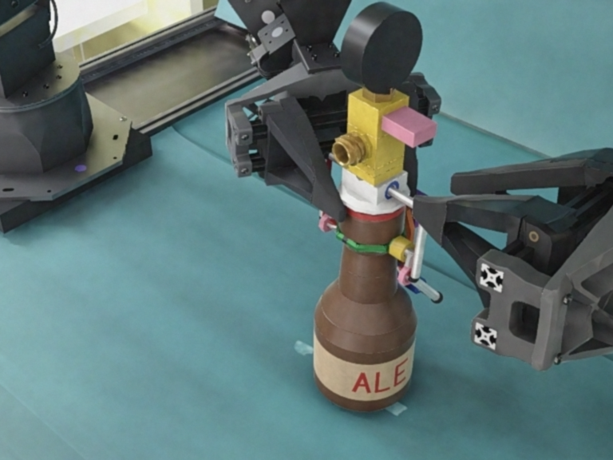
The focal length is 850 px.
The pink rectangular block at [409, 123] is how far from the camera?
[1] 4.7 in
[2] 9.7 in
[3] 19.7 in
Answer:
3
I'm trying to tell which is farther from the camera, the gauge at [366, 60] or the bottle at [363, 327].
[1] the bottle
[2] the gauge
Answer:
1
What's the 3D distance the stopper at [376, 198] to the segmented rod at [417, 259]?
[1] 4.9 in
[2] 3.1 in
[3] 1.9 in
[4] 7.8 in
Answer:
3
For the surface at [567, 407] and the segmented rod at [417, 259], which is farther from the camera?
[1] the segmented rod at [417, 259]
[2] the surface at [567, 407]
Answer:
2
